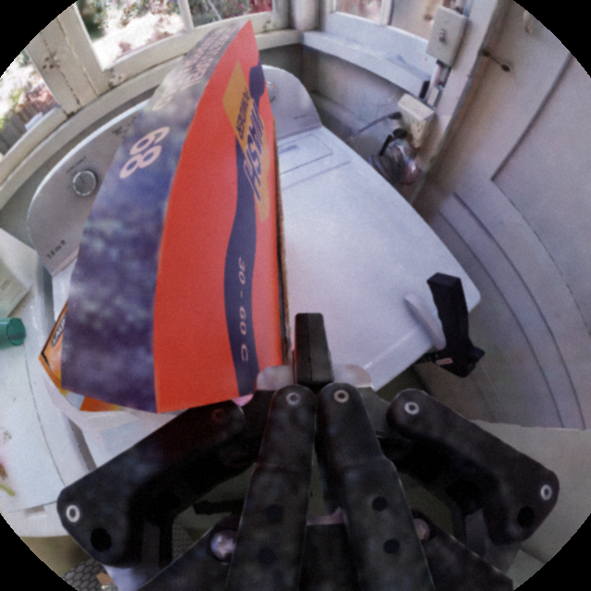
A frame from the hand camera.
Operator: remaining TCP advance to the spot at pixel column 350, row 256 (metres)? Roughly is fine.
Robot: 0.28 metres
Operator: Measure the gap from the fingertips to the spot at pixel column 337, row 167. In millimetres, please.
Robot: 445 millimetres
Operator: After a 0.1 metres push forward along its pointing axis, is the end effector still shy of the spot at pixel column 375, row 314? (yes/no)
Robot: yes
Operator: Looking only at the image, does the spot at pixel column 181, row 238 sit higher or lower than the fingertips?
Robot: higher
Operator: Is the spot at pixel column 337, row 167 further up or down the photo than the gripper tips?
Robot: up
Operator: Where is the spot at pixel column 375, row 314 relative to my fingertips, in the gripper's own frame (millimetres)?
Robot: right 110 millimetres, down 137 millimetres, forward 208 millimetres
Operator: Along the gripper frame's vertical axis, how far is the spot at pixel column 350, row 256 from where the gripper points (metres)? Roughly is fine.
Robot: down 0.08 metres
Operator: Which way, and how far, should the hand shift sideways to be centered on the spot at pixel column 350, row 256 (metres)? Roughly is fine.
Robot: right 0.08 metres
